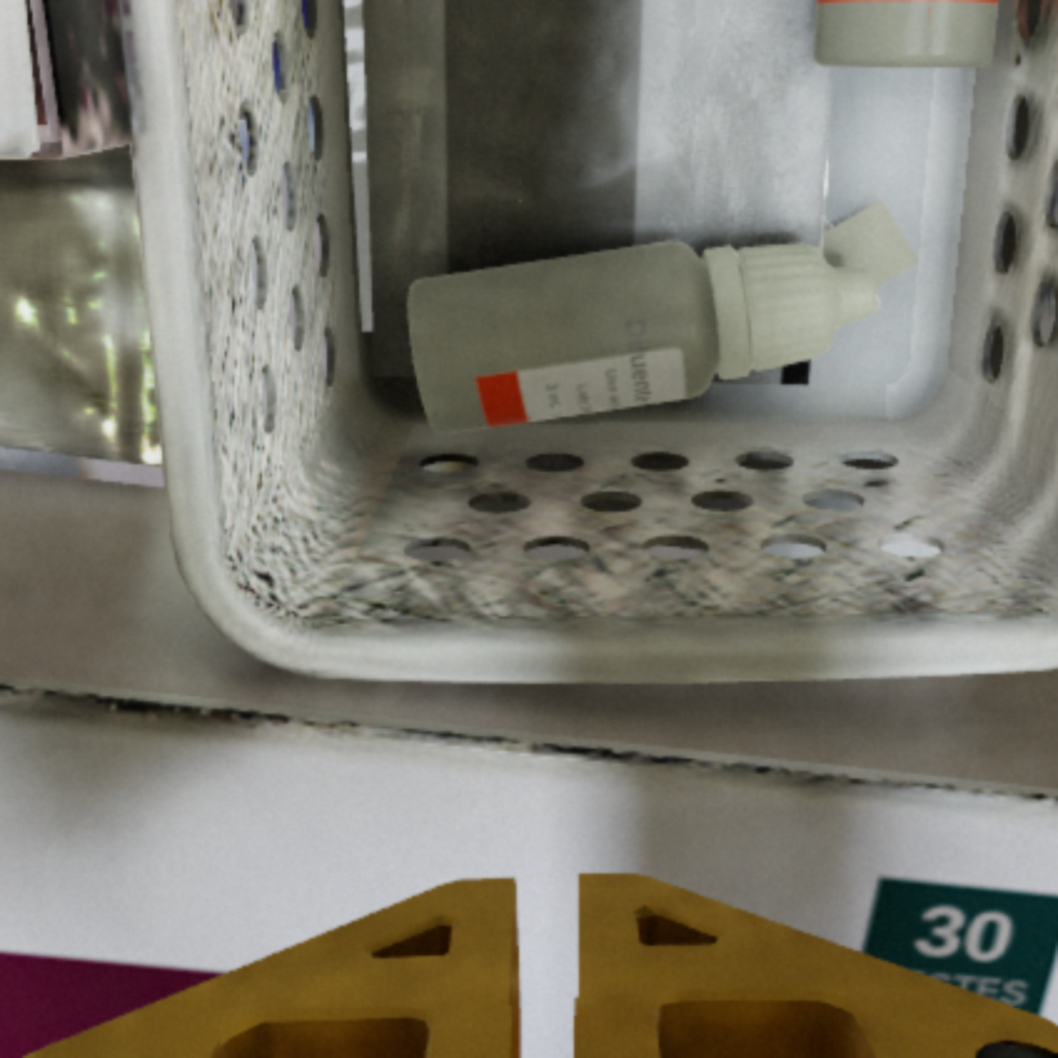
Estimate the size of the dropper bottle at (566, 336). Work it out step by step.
True span ≈ 4.3 cm
Opposite edges: (414, 359), (715, 314)
Span in the image = √((715 - 414)² + (359 - 314)²) = 304 px
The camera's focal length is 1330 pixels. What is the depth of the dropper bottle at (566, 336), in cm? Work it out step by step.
Depth = focal length · true span / span in the image = 1330 · 4.3 / 304 = 18.8 cm
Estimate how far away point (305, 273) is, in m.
0.188
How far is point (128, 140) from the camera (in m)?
0.144
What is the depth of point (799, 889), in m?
0.164
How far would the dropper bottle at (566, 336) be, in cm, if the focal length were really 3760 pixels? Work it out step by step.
Depth = focal length · true span / span in the image = 3760 · 4.3 / 304 = 53.2 cm
